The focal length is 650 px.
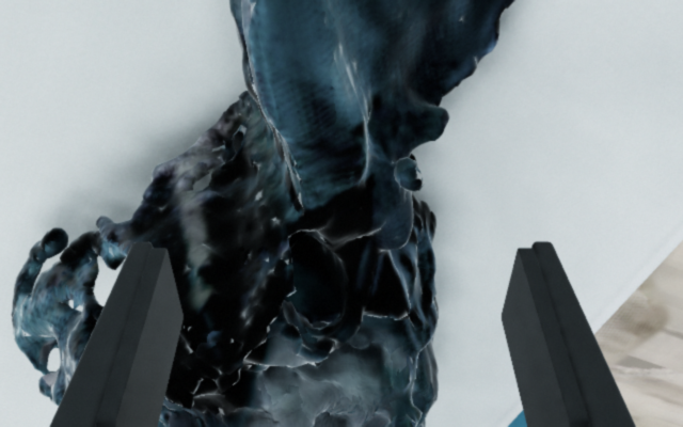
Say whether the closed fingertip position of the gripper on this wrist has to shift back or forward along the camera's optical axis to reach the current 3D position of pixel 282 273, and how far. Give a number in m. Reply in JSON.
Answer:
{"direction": "forward", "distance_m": 0.034}

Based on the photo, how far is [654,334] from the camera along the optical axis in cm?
137.5

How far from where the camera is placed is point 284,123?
0.169 m

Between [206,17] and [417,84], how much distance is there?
76 millimetres

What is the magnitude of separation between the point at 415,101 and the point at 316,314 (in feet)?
0.257

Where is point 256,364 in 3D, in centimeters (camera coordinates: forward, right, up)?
(19.5, -2.6, -4.5)

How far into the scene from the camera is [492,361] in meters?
0.320

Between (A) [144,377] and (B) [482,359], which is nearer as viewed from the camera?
(A) [144,377]

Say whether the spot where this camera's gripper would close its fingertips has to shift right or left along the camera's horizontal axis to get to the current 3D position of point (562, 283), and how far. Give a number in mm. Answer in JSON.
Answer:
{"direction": "right", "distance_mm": 42}

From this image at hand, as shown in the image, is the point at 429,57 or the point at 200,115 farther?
the point at 200,115

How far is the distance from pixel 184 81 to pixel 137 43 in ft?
0.067

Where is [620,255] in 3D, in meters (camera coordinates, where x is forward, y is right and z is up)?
(0.282, 0.121, -0.018)

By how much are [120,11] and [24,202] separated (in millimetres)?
96

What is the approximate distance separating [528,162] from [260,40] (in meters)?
0.132

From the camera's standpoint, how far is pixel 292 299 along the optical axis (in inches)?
8.76

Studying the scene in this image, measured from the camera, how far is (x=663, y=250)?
28.0 centimetres

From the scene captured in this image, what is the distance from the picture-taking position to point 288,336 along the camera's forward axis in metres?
0.186

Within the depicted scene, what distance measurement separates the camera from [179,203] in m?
0.219

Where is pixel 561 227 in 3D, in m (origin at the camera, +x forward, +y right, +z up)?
(0.273, 0.093, -0.006)

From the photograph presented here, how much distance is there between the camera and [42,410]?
13.47 inches

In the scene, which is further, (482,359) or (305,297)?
(482,359)

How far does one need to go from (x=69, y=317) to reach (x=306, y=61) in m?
0.124

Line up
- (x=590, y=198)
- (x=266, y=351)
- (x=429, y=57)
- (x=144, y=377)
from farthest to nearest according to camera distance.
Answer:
(x=590, y=198) > (x=429, y=57) > (x=266, y=351) > (x=144, y=377)

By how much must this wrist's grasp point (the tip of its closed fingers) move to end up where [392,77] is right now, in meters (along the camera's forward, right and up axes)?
(0.059, 0.015, 0.057)

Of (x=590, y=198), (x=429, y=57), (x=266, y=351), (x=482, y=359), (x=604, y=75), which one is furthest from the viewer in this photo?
(x=482, y=359)

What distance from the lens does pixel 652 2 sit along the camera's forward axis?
0.218 m

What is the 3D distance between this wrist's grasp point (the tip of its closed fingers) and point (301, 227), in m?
0.047
